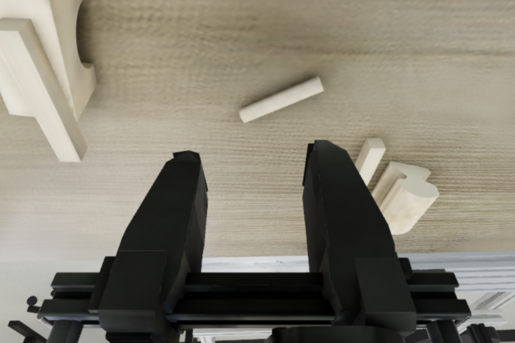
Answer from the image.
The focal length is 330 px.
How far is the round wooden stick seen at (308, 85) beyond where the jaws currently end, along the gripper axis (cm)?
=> The gripper's remaining advance to be level with the round wooden stick seen at (308, 85) is 7.0 centimetres.
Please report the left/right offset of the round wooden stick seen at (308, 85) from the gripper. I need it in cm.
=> The lateral offset of the round wooden stick seen at (308, 85) from the gripper fingertips is 2.8 centimetres right.
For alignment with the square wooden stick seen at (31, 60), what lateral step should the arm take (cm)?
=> Relative to the jaws, the side-to-side position of the square wooden stick seen at (31, 60) is 8.2 centimetres left.
